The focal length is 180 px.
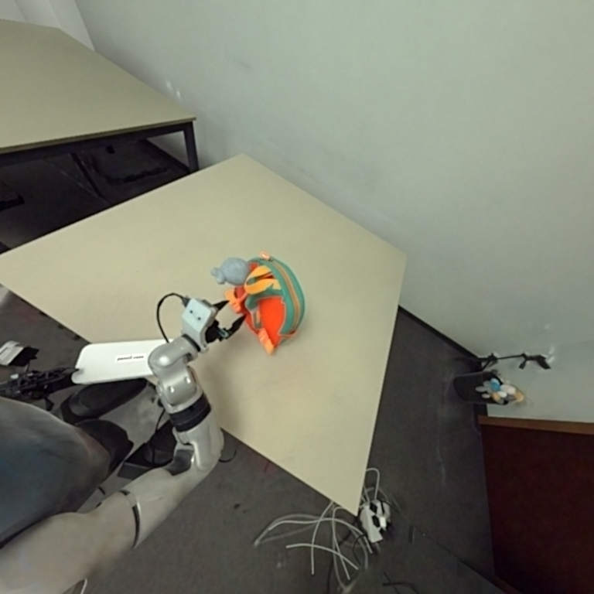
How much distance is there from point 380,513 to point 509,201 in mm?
1922

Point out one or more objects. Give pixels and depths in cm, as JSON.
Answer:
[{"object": "white pencil case", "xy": [106, 364], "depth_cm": 43.5}]

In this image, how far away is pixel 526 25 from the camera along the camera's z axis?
680 mm

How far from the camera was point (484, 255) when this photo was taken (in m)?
1.233

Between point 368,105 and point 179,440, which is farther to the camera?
point 368,105

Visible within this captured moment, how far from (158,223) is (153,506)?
0.810 metres

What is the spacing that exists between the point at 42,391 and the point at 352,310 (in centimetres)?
89.6

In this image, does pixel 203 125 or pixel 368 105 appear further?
pixel 203 125

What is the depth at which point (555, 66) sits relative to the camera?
2.315 feet

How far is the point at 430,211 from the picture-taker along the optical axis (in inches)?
47.67

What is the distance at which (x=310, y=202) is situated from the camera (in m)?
1.066

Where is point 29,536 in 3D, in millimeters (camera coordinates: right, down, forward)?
(-257, 229, 173)

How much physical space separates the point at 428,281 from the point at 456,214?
56.4 cm

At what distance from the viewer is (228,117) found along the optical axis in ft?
4.657

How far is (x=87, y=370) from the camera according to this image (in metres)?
0.421

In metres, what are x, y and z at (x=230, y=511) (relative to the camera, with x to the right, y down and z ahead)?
(-0.338, 1.085, 0.911)

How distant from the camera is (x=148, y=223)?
2.254ft

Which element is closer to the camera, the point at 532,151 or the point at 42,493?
the point at 42,493
